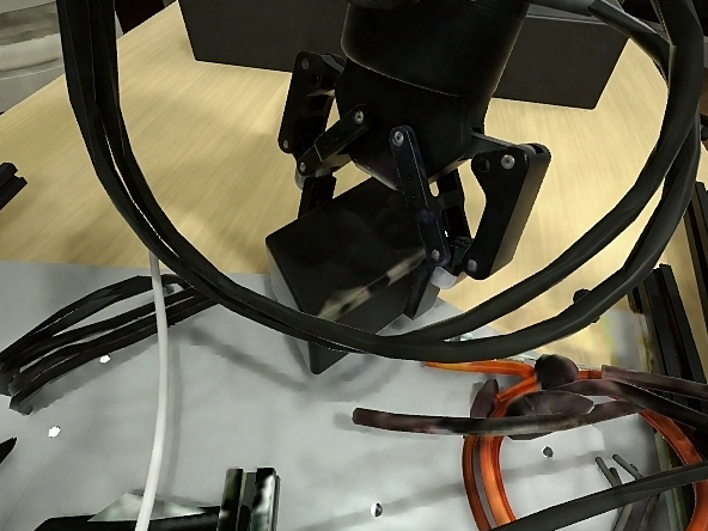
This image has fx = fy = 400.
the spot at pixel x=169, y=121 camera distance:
41 centimeters
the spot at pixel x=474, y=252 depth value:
18 centimeters
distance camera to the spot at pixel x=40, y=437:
20 centimeters
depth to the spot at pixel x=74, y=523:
17 centimeters
